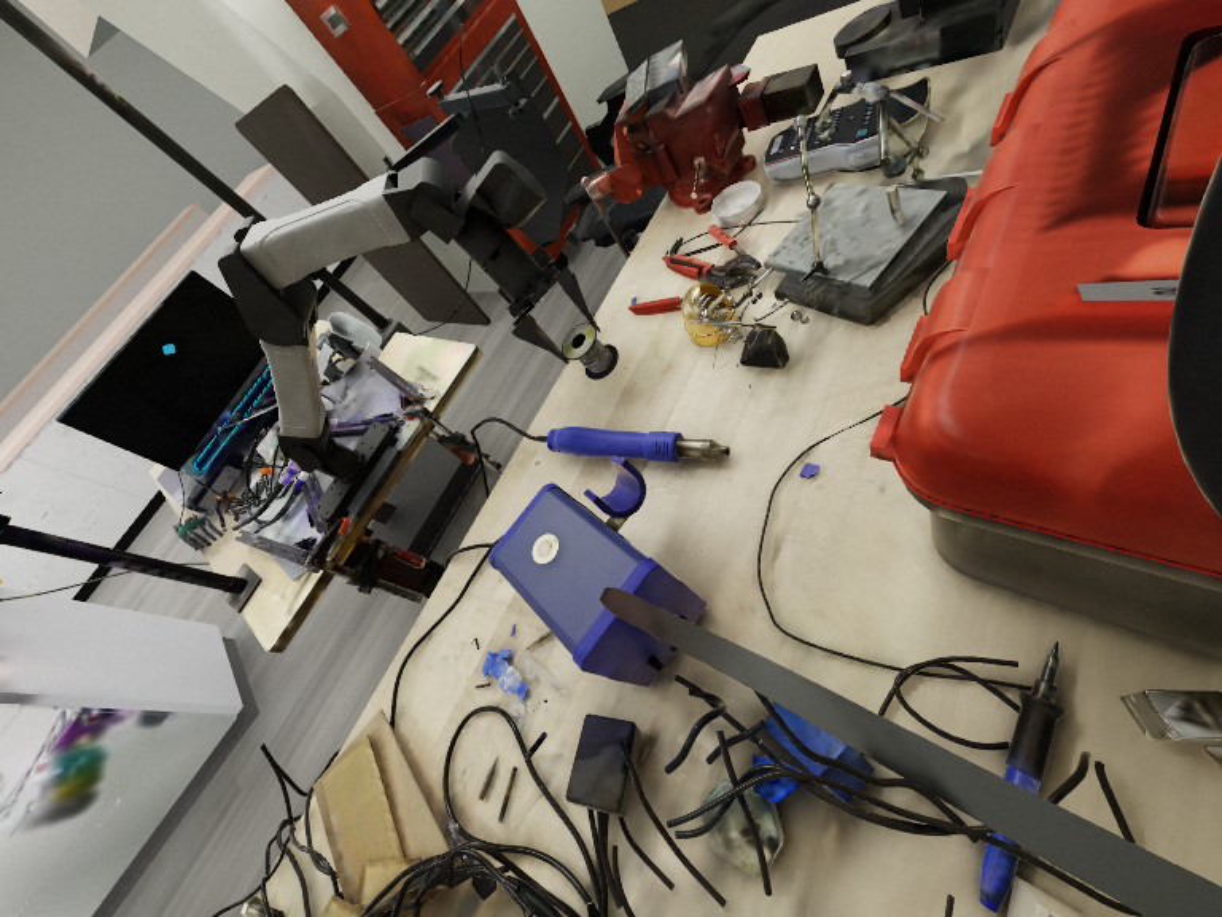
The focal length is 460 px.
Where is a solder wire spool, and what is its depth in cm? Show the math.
Position in the image: (595, 355)
Endpoints: (569, 332), (609, 372)
Span in the image = sqrt((609 - 569)^2 + (372 - 332)^2) = 57 px
Actual span ≈ 7.5 cm
Depth = focal length * actual span / span in the image = 460 * 7.5 / 57 = 60.5 cm
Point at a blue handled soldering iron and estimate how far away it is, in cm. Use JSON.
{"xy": [1036, 729], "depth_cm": 30.2}
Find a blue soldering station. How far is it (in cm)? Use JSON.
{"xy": [586, 556], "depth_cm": 38.7}
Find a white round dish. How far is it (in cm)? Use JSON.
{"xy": [740, 206], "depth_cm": 72.8}
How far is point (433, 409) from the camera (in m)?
0.92
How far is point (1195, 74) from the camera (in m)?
0.25
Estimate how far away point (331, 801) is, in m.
0.51
